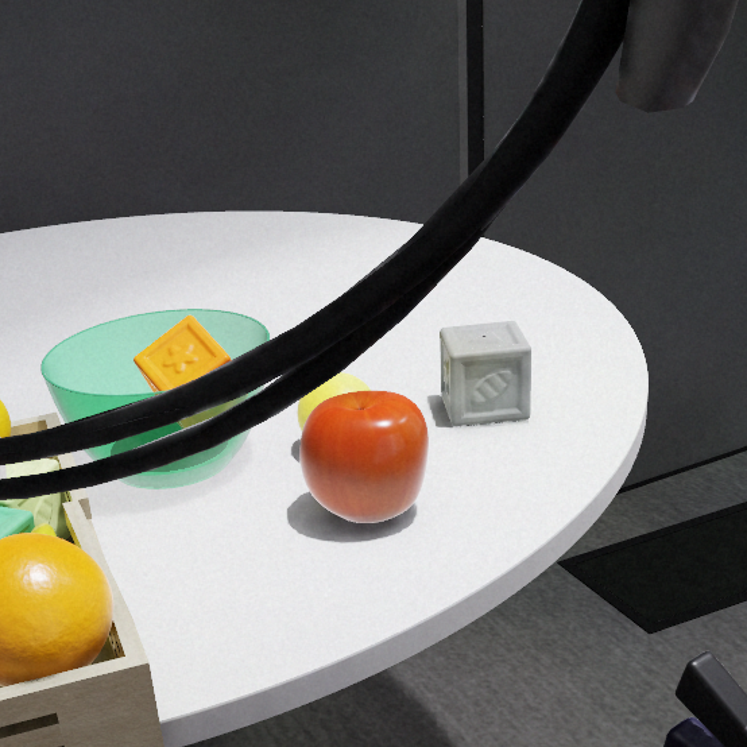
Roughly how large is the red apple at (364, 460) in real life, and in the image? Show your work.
True size ≈ 7.8 cm
Edges: (364, 391), (364, 523)
Apparent size = 523 − 391 = 132 px
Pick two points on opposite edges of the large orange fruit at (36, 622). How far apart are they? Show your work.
True size ≈ 6.5 cm
Edges: (14, 534), (50, 675)
Apparent size = √((50 − 14)² + (675 − 534)²) = 146 px
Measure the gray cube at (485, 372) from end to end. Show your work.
True size ≈ 7.2 cm
Edges: (484, 323), (487, 423)
Apparent size = √((487 − 484)² + (423 − 323)²) = 100 px
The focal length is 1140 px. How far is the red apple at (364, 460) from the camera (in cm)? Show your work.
Distance = focal length × true size / apparent size = 1140 × 7.8 / 132 = 67.4 cm
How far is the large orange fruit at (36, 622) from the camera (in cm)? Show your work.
Distance = focal length × true size / apparent size = 1140 × 6.5 / 146 = 50.8 cm
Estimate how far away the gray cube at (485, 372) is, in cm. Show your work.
Distance = focal length × true size / apparent size = 1140 × 7.2 / 100 = 82.1 cm
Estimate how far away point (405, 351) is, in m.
0.913
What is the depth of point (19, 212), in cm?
148.9
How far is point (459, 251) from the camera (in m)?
0.142
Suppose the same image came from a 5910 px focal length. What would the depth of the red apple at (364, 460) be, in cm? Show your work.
Distance = focal length × true size / apparent size = 5910 × 7.8 / 132 = 349.2 cm
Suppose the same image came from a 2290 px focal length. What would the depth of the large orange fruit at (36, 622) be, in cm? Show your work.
Distance = focal length × true size / apparent size = 2290 × 6.5 / 146 = 102.0 cm
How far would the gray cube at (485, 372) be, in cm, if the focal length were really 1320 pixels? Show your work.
Distance = focal length × true size / apparent size = 1320 × 7.2 / 100 = 95.0 cm
